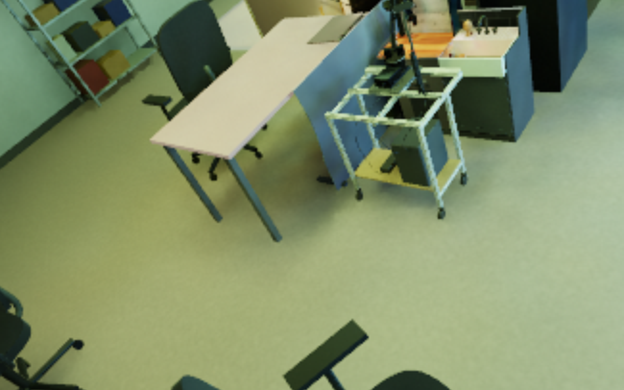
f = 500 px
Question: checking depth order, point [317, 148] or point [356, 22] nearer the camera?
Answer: Point [356, 22].

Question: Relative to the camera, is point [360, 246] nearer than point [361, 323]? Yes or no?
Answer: No.

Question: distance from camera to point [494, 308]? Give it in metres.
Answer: About 2.09 m.

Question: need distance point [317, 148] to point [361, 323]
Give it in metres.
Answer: About 1.49 m.

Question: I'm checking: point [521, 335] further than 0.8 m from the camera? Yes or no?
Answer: Yes.

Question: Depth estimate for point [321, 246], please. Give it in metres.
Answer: About 2.74 m.

